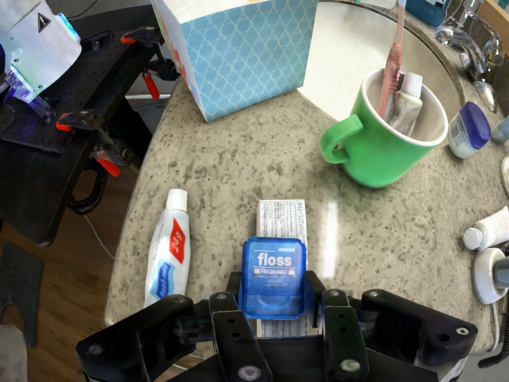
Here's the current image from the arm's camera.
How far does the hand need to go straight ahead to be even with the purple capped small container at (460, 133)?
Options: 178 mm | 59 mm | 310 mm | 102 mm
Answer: 59 mm
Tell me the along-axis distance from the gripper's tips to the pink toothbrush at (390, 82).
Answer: 7 mm
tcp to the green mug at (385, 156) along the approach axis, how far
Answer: 11 mm
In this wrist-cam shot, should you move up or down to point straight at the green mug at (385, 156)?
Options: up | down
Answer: up
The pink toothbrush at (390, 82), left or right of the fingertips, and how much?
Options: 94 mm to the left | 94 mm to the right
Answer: 94 mm to the right
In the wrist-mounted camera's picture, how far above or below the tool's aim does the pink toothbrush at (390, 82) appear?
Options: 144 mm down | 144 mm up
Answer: 144 mm up
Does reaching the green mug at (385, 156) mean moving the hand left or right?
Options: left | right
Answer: right
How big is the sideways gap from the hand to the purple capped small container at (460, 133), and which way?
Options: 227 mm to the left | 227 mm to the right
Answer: 227 mm to the right
